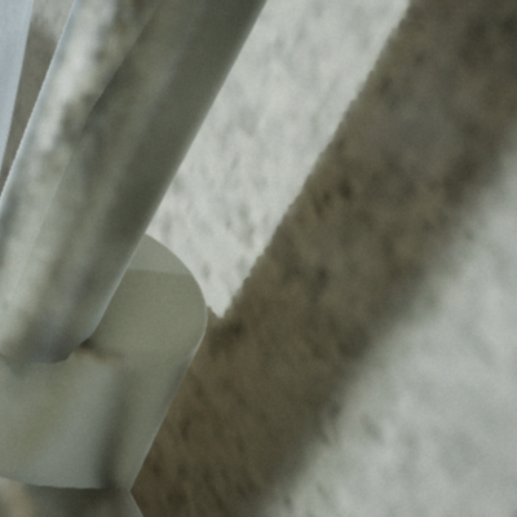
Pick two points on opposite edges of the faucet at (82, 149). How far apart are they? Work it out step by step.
Actual size ≈ 2.4 cm
Opposite edges: (28, 121), (166, 193)
Size in pixels = √((166 - 28)² + (193 - 121)²) = 156 px
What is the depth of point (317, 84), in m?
0.164
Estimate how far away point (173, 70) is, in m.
0.110
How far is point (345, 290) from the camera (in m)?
0.157
